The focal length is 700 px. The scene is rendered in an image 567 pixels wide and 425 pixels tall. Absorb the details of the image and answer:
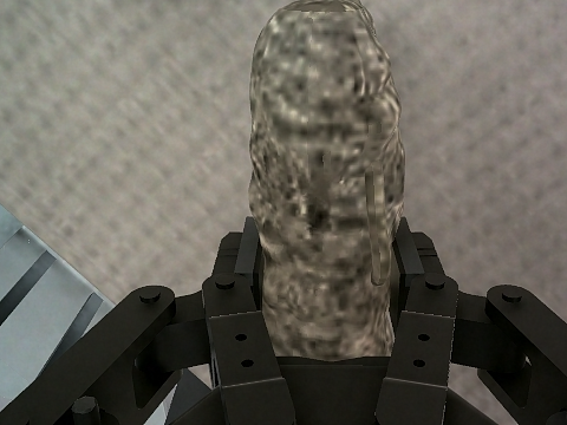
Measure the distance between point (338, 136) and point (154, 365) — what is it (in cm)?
7.4

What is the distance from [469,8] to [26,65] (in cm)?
16.6

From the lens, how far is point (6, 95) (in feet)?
0.894

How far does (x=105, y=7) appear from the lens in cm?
25.9

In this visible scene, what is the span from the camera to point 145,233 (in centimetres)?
29.0

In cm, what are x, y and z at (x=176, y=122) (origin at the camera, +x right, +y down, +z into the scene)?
(-4.1, -3.5, 27.3)

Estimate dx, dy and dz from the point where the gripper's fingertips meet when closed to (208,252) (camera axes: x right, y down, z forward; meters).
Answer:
(-0.044, 0.004, 0.073)

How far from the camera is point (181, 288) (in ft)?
0.979

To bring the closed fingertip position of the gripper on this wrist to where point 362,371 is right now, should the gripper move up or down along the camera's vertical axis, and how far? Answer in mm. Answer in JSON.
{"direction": "down", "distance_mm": 22}

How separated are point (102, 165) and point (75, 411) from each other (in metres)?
0.155

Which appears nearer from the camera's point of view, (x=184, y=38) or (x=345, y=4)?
(x=345, y=4)

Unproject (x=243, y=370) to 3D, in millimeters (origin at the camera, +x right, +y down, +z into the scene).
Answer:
(-8, 32, 142)

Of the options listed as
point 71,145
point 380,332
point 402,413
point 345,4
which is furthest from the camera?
point 71,145

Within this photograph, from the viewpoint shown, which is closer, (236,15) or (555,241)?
(236,15)

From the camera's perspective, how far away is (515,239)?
284 mm

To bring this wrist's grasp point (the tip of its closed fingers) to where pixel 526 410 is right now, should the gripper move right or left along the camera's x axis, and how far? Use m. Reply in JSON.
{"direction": "right", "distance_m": 0.043}

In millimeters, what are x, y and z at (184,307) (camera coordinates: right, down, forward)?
(-25, 24, 180)

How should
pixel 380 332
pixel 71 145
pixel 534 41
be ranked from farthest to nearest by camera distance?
1. pixel 71 145
2. pixel 534 41
3. pixel 380 332

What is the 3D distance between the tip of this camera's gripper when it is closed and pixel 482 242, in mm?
95

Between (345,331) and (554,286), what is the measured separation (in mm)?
138

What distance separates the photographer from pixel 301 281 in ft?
0.625

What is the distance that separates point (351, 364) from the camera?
0.504ft

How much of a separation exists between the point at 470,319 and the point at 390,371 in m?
0.041

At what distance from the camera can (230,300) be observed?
0.570 ft

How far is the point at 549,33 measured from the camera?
0.255 m

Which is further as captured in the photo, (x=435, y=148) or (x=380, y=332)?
(x=435, y=148)

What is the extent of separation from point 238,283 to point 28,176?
14.0 centimetres
